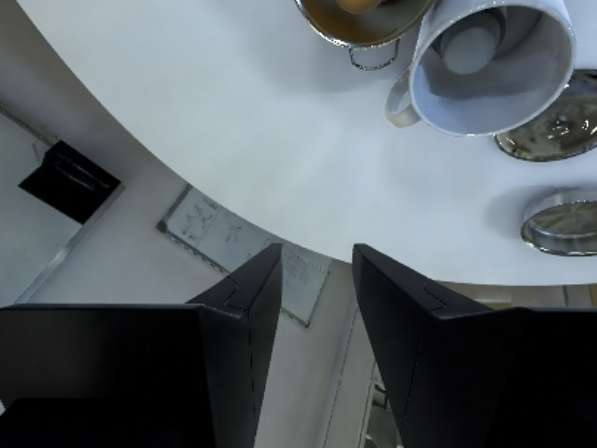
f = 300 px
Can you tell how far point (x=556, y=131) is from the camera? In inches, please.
around 10.2 inches

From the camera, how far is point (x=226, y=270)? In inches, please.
around 52.0 inches

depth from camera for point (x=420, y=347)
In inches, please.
around 2.5 inches

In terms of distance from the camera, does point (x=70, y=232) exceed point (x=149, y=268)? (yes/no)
no

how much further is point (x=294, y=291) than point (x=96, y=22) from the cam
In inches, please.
around 47.3 inches

